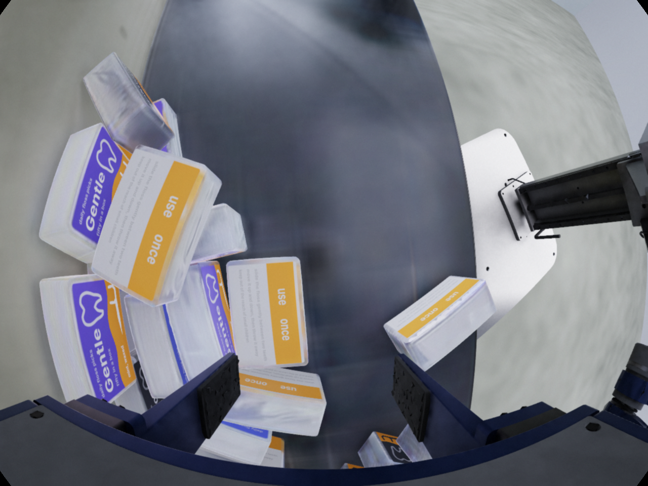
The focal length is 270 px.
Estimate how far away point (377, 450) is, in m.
0.21
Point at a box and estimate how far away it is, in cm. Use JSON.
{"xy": [133, 229], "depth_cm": 13.2}
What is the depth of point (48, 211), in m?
0.11
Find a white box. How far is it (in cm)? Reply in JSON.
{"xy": [259, 295], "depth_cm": 19.7}
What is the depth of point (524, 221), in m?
0.69
